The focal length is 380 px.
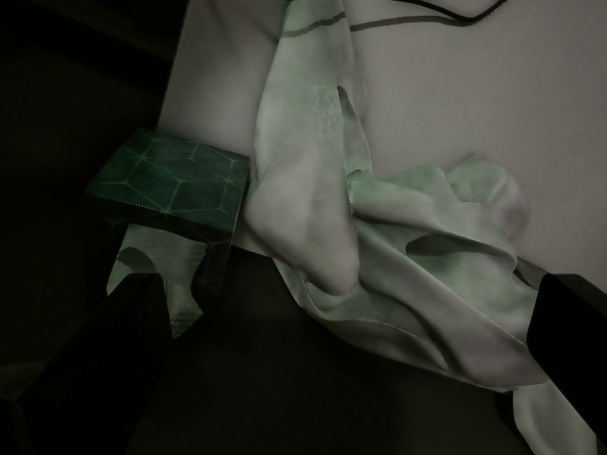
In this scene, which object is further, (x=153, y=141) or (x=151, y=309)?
(x=153, y=141)

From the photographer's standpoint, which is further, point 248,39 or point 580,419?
point 580,419

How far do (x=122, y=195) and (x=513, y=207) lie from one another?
32.0 centimetres

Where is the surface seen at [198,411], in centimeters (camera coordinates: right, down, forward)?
(-8.2, 14.4, 29.9)

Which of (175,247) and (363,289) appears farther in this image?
(363,289)

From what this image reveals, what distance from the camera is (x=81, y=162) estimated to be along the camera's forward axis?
47.9 cm

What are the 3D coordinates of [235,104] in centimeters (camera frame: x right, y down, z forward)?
(-6.4, -11.6, 36.3)

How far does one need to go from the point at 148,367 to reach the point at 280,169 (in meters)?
0.280

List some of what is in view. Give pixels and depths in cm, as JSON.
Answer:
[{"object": "white crumpled cloth", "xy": [342, 265], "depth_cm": 38.6}, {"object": "patterned tissue box", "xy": [138, 177], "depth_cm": 29.7}, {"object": "black keyboard cable", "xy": [484, 13], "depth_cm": 32.4}]

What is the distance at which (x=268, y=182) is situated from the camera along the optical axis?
35.1cm

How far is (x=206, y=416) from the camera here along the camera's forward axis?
0.299 m

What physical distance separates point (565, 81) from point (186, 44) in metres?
0.352

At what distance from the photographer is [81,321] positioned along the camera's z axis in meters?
0.316

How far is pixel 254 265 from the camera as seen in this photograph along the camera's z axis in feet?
1.522

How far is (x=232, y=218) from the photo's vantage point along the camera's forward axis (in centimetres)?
30.1

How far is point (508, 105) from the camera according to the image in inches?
14.75

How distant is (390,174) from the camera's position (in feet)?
1.353

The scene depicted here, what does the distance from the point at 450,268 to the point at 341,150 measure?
137mm
